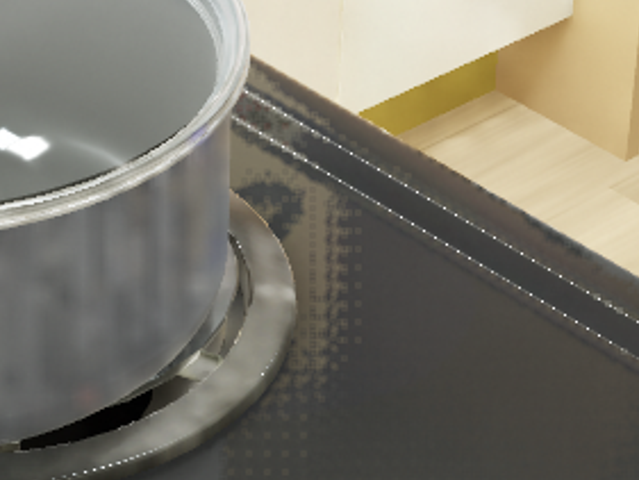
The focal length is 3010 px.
What depth would a depth sensor at the camera report for the point at column 517, row 469?

Its depth is about 831 mm.

Give me the direct distance from the point at column 460, row 224 to the point at column 517, row 469.

Estimated: 112 mm.

What's the depth of the point at column 112, row 424 in this frame?

Somewhere near 887 mm.

Checking: how far is the point at column 60, row 319 from my camera right now?

The depth is 787 mm.

Distance of the point at column 412, row 453 from the lens?

That's 835 mm.

